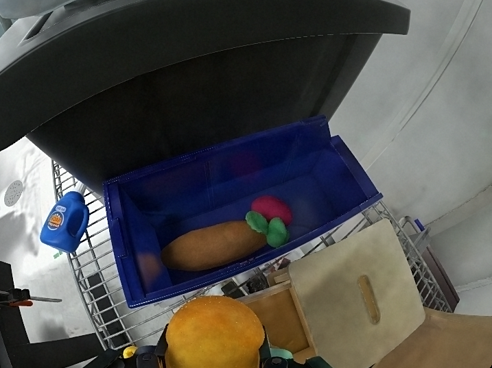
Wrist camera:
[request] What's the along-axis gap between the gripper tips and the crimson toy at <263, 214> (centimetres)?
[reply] 15.1 centimetres from the fingertips.
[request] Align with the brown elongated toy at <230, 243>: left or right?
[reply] Going by the photo, right.
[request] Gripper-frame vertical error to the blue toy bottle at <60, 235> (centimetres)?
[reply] You'd move 3.5 centimetres up.
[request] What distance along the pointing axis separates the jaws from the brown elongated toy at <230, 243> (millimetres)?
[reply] 118 millimetres.
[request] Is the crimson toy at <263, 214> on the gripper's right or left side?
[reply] It's right for the crimson toy at <263, 214>.
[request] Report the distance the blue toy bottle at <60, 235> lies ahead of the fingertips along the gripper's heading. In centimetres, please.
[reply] Around 12.5 centimetres forward.
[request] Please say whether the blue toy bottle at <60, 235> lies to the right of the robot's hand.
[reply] no
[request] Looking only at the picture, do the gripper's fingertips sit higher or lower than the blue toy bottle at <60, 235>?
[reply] In the picture, the gripper's fingertips appear lower than the blue toy bottle at <60, 235>.
